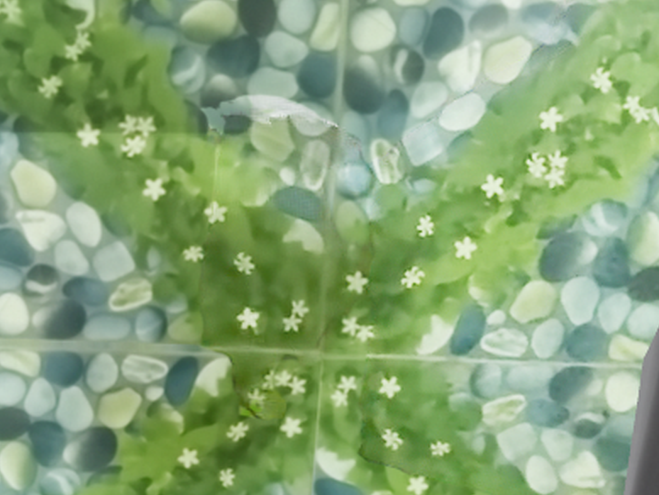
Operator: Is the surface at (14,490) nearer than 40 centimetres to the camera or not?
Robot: No.
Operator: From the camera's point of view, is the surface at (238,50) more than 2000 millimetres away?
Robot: No.
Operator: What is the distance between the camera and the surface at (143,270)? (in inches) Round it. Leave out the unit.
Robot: 40
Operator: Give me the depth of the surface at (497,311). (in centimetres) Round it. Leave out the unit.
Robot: 108
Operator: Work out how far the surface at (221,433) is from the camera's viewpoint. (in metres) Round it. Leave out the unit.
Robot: 1.05
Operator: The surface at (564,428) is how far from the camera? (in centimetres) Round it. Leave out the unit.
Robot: 111
